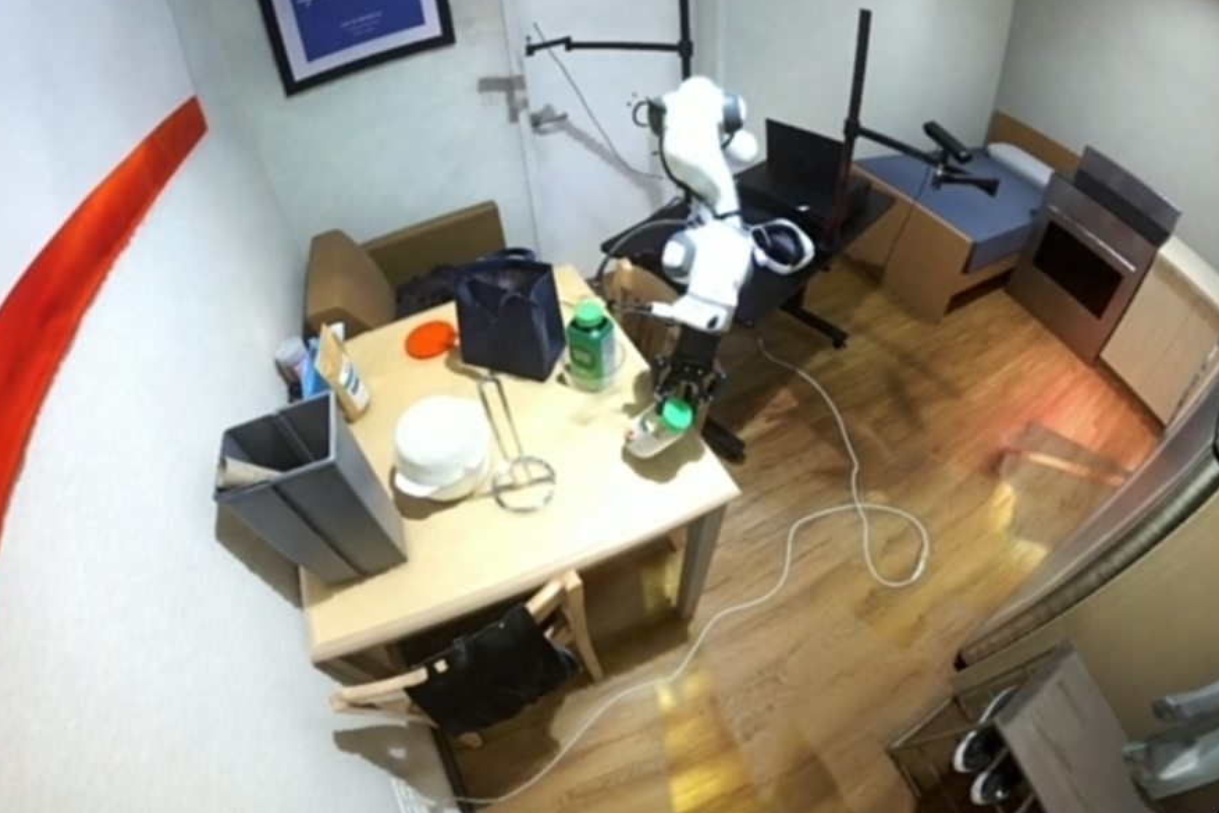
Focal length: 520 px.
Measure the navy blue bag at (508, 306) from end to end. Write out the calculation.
Physical span ~ 31.5 cm
Endpoints: (500, 249), (518, 377)
Apparent span = sqrt((518 - 500)**2 + (377 - 249)**2) = 129 px
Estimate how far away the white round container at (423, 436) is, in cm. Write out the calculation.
Physical span ~ 19.2 cm
Endpoints: (402, 477), (471, 408)
Apparent span = sqrt((471 - 402)**2 + (477 - 408)**2) = 98 px
Distance = focal length * physical span / apparent span = 520 * 19.2 / 98 = 101.9 cm
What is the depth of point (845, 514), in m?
1.738
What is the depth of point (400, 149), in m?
1.789
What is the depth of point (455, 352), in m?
1.325
